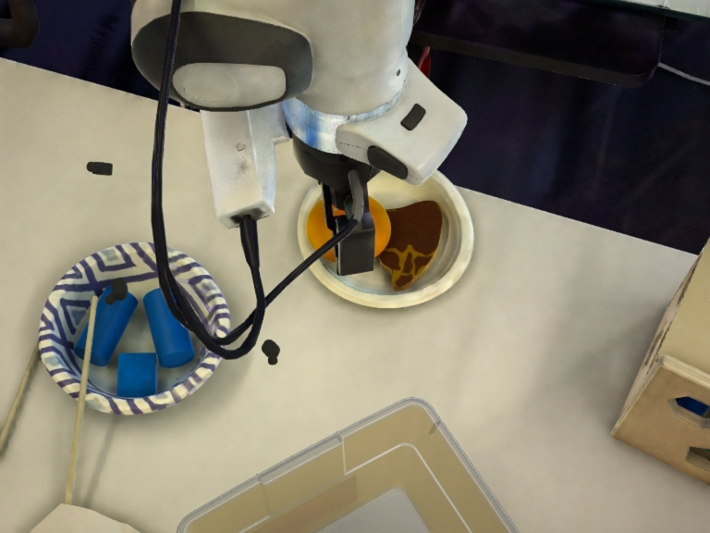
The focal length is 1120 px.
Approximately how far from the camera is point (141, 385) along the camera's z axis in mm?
884

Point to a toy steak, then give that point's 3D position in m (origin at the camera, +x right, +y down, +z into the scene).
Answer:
(405,270), at (0.043, 0.004, 0.949)

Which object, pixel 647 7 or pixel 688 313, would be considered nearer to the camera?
pixel 688 313

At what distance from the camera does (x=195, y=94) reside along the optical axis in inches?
27.41

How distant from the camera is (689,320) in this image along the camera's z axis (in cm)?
80.7

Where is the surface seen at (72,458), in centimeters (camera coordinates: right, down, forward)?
(-21.2, 14.4, 84.1)

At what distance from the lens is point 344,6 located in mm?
654

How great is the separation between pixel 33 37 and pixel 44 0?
0.720 metres

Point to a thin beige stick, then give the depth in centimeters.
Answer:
(81, 398), 85.2 centimeters

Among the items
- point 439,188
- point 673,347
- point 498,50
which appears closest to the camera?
point 673,347

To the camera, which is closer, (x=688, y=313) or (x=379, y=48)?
(x=379, y=48)

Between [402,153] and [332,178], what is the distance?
8.6cm

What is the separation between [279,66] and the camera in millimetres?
674

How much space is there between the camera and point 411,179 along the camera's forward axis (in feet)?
2.502

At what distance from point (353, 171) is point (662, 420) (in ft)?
0.980

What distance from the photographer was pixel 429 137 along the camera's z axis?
761 millimetres

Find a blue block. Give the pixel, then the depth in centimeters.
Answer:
[142,371], 88.8 centimeters

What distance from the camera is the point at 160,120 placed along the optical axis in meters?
0.610

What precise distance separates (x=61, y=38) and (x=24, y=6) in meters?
0.670

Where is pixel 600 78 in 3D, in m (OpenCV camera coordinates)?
(0.199, -0.152, 0.906)
